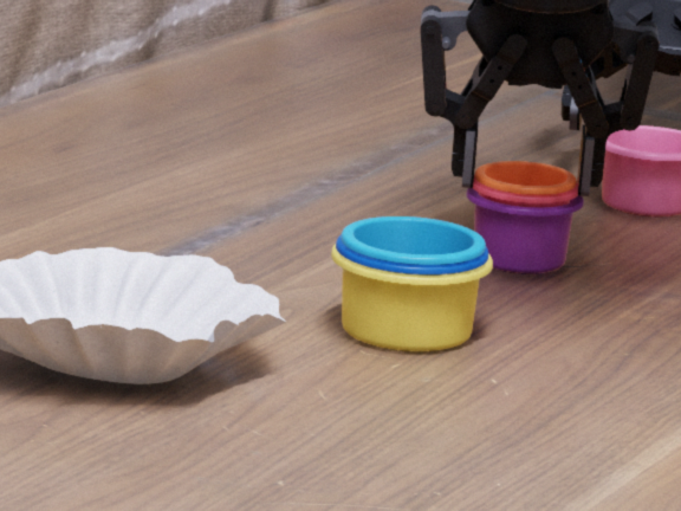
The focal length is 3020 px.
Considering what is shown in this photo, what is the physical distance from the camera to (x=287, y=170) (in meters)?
1.943

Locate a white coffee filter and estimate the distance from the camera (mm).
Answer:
(130, 306), 1613 mm

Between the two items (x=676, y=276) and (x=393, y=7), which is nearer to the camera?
(x=676, y=276)

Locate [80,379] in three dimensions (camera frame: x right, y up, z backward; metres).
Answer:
(-0.132, -0.063, -1.540)

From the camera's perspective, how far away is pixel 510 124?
2.094 metres

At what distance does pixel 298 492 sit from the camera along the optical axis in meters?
1.410

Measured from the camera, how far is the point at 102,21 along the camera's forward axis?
7.079ft

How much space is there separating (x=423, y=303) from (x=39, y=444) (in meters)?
0.251

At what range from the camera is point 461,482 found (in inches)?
56.57

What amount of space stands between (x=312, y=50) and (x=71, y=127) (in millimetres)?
311

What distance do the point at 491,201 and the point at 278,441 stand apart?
1.063 ft

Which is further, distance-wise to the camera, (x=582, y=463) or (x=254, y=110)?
(x=254, y=110)

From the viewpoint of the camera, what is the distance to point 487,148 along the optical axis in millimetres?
2029

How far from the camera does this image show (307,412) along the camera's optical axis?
1.515m

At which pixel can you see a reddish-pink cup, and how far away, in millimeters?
(503, 199), 1742 millimeters

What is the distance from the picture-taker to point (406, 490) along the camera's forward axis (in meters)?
1.422

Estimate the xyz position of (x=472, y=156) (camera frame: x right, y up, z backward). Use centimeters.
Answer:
(7.7, 5.7, -175.2)

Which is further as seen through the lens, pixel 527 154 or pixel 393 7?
pixel 393 7

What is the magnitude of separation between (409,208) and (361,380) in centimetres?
32.7

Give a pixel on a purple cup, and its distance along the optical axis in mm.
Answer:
[547, 237], 1752 mm

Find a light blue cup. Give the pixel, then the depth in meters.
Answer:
(408, 244), 1.661 meters
